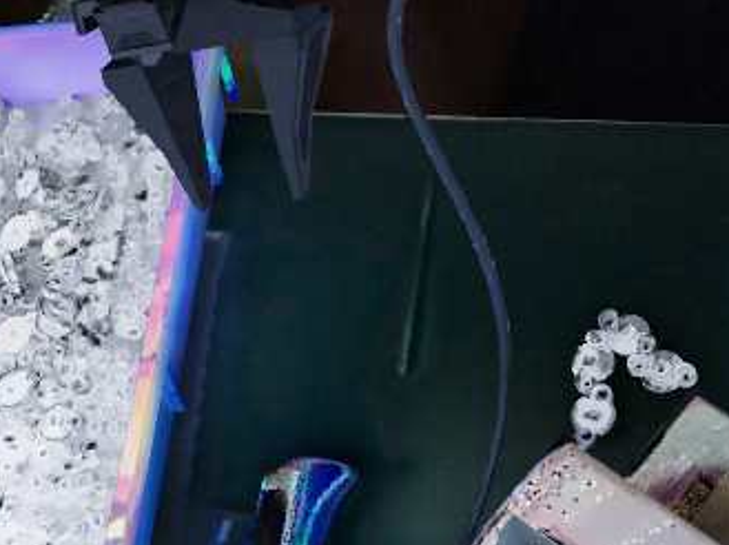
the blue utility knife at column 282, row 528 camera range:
75.3 cm
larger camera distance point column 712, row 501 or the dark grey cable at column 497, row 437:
the dark grey cable at column 497, row 437
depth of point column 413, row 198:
83.7 cm
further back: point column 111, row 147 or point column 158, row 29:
point column 111, row 147
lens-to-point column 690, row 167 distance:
80.2 cm
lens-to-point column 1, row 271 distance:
82.8 cm
